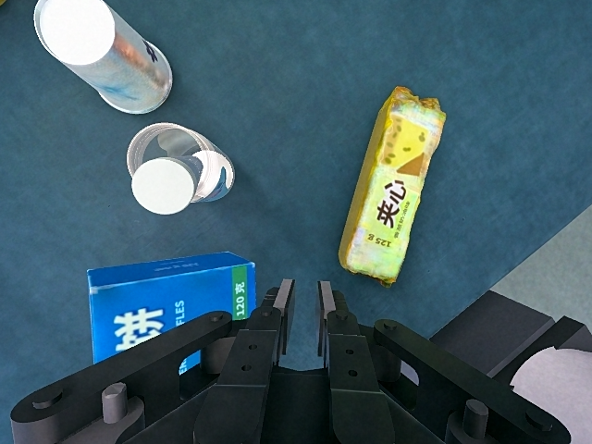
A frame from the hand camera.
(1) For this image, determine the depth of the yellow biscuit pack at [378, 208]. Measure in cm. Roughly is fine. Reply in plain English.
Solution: I'd estimate 27 cm.
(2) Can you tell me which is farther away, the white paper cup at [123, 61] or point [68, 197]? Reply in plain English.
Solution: It's point [68, 197].
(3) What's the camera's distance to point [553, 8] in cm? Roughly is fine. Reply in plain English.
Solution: Point [553, 8] sits about 31 cm away.
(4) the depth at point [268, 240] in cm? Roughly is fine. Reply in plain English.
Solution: Roughly 32 cm from the viewpoint.
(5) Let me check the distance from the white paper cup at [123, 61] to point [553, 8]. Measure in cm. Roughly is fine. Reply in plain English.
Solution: Estimated: 48 cm.
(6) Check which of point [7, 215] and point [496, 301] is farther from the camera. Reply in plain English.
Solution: Point [496, 301] is farther.
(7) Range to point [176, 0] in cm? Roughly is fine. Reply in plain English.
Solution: I'd say 29 cm.
